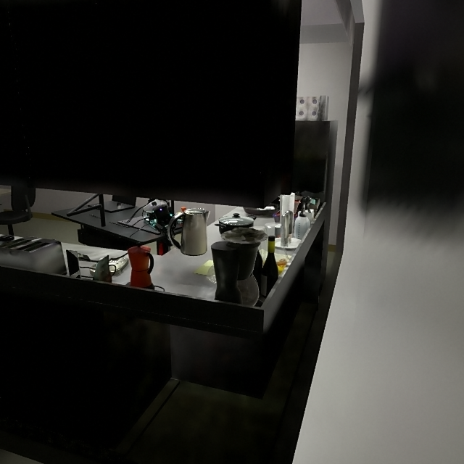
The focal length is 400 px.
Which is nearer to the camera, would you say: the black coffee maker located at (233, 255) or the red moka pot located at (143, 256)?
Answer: the black coffee maker
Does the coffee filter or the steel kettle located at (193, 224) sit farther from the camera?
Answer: the steel kettle
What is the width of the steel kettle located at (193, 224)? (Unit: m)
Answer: 0.20 metres
